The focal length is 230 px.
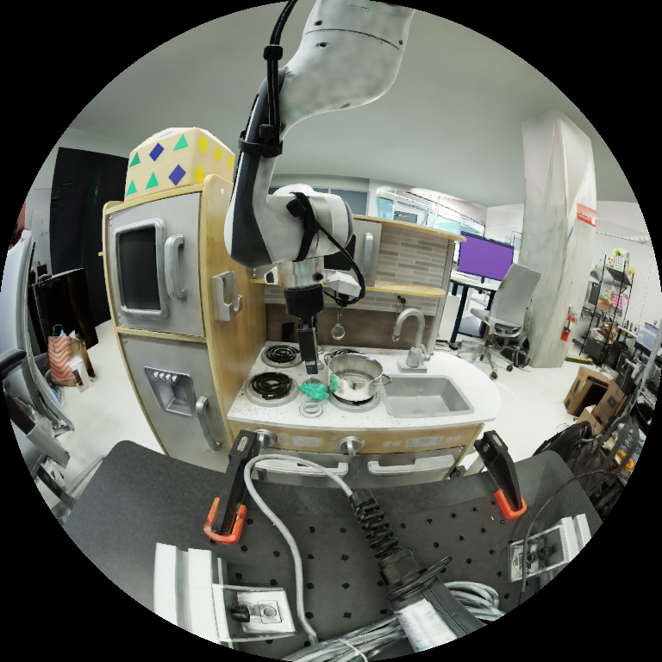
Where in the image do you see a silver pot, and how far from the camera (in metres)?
(351, 371), 0.596 metres

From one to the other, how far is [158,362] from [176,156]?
1.327 feet

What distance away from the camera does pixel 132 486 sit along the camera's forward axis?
0.129 metres

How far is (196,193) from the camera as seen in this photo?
0.266m

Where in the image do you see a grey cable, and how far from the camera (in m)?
[265,457], 0.174 m

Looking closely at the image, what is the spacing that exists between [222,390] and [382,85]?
53.4 cm

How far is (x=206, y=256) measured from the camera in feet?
1.018

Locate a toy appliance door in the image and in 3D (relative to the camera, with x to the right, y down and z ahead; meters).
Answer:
[158, 291], at (-0.309, -0.070, 0.325)

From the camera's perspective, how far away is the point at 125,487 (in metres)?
0.124

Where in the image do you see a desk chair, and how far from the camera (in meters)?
(498, 325), 1.627 meters

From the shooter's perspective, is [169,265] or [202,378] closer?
[169,265]

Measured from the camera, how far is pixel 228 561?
0.308ft

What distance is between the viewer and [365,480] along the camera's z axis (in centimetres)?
54.2

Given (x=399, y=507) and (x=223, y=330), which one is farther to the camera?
(x=223, y=330)

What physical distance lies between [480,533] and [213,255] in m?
0.498

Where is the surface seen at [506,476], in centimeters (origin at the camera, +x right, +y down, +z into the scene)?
(17.7, 14.7, 15.0)

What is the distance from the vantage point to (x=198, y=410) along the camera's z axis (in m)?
0.396

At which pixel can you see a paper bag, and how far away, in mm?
[77,348], 946 mm

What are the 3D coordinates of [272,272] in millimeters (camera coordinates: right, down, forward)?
(-110, -110, 416)

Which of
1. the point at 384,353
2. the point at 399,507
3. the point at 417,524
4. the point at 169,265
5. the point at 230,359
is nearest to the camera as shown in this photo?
the point at 417,524

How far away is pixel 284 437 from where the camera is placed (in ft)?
1.508

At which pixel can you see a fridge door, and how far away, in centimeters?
(184,422), 45.5 centimeters

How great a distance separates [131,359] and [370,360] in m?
0.588
